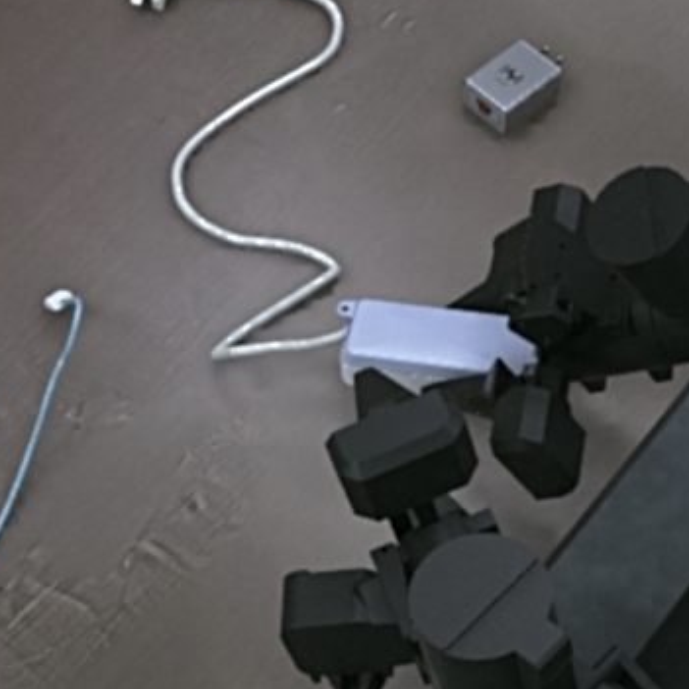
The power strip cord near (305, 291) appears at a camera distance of 106.1 centimetres.
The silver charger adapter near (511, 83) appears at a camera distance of 112.1 centimetres.
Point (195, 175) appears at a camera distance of 112.8 centimetres.
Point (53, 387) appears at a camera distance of 99.8 centimetres.
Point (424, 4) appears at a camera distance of 119.8 centimetres.
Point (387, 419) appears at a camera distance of 73.6 centimetres.
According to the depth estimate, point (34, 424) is 103.2 centimetres from the camera.
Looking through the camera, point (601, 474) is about 99.6 centimetres away.
